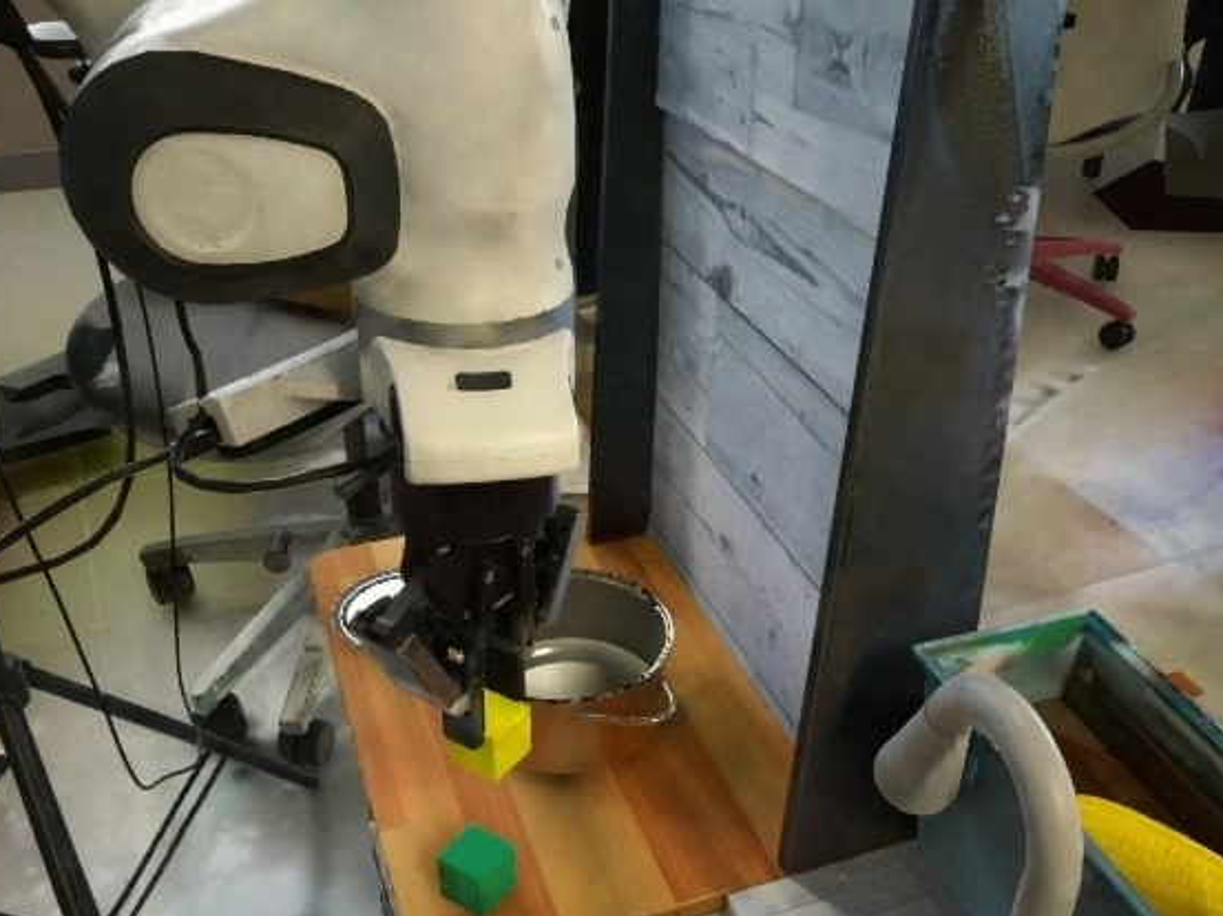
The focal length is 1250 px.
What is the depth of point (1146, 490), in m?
2.16
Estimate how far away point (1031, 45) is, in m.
0.47
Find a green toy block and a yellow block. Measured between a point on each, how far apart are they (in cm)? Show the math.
Green toy block: pixel (478, 875), depth ≈ 62.7 cm
Yellow block: pixel (505, 733), depth ≈ 60.5 cm
Difference across the image ≈ 7.7 cm
Depth difference = 62.7 − 60.5 = 2.2 cm
Distance = √(difference across the image² + depth difference²) = √(7.7² + 2.2²) = 8.0 cm
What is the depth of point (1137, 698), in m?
0.56
